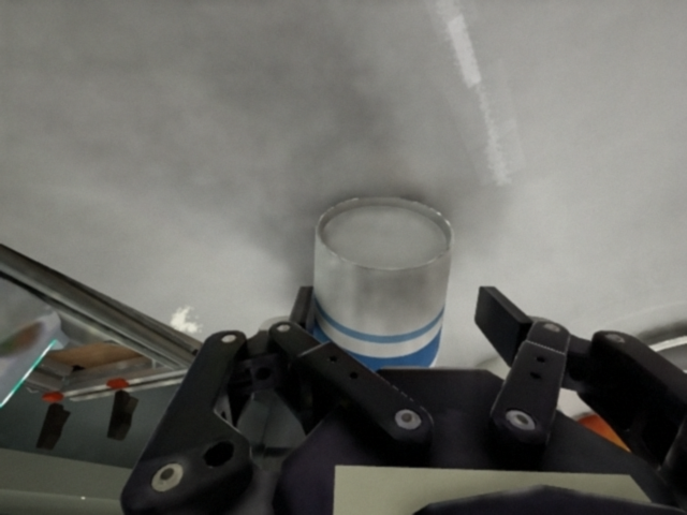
Between the surface at column 356, row 499 and the surface at column 539, row 182, how much farther out is the latter, in inches? 3.7
How far off is the surface at column 527, row 163 from whoever took this picture, in inches? 5.6
Which of these two is further from the camera: the surface at column 291, row 89, the surface at column 348, row 500? surface at column 291, row 89
For this image, is the surface at column 656, row 61 less than 7 in away from the camera? Answer yes or no. Yes
